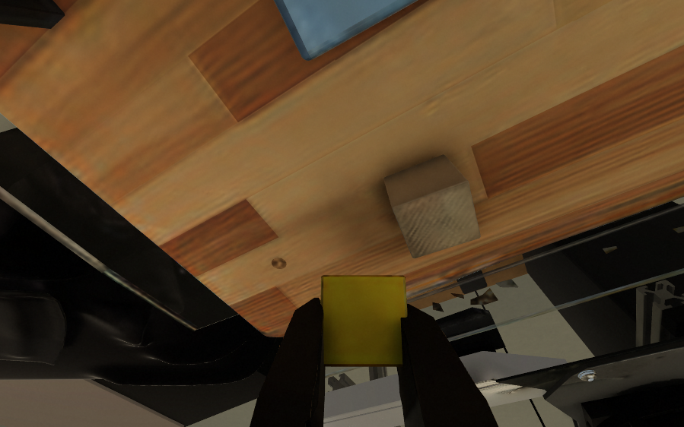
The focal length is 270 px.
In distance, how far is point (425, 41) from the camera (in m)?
0.098

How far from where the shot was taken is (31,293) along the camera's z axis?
0.620 feet

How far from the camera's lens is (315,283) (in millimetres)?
169

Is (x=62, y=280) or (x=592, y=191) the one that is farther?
(x=62, y=280)

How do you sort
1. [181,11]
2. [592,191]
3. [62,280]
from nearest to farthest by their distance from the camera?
1. [181,11]
2. [592,191]
3. [62,280]

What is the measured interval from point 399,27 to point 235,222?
0.118 meters

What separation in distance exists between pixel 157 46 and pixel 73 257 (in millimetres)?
212

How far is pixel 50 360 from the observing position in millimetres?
227

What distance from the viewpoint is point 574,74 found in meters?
0.104

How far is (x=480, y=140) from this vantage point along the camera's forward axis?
0.118 m

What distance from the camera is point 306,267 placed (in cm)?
16.1

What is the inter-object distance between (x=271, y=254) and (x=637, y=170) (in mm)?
190

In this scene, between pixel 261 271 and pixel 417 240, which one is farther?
pixel 261 271

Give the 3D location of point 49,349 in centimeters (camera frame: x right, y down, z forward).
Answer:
(-23.9, 11.1, 22.1)

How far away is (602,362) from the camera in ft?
0.551

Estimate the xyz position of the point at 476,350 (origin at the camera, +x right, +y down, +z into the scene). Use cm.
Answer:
(12.0, 12.2, 24.0)

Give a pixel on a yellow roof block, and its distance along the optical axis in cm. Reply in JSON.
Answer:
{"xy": [348, 337], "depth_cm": 8.8}

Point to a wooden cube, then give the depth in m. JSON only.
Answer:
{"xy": [430, 222], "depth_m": 0.108}
